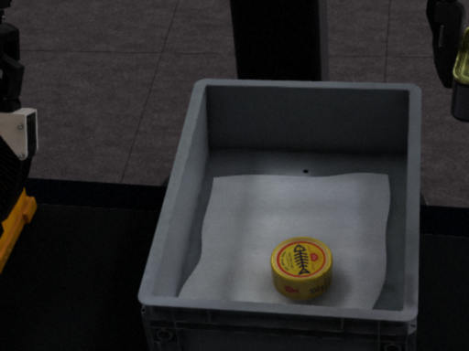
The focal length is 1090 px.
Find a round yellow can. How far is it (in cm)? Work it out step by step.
Location: (297, 279)
Opposite edges: (301, 236), (301, 300)
Size in pixels = 300 − 236 = 64 px
True size ≈ 8.0 cm
Depth = focal length × true size / size in pixels = 1090 × 8.0 / 64 = 136.2 cm
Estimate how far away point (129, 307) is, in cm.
130.6
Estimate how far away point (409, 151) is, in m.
1.31
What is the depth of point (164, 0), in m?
3.12
